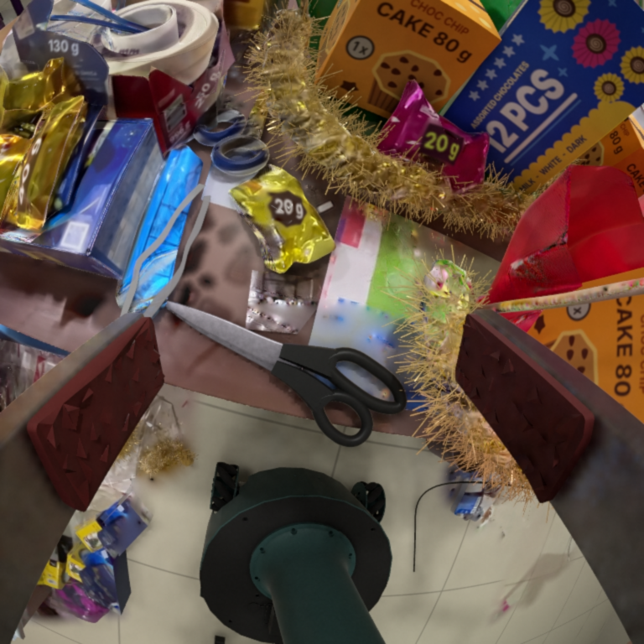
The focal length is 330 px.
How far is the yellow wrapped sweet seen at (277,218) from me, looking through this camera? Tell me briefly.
Estimated at 211 millimetres.
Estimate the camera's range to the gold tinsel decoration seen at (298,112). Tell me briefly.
Around 176 millimetres.
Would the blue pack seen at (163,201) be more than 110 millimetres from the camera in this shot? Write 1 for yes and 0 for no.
1
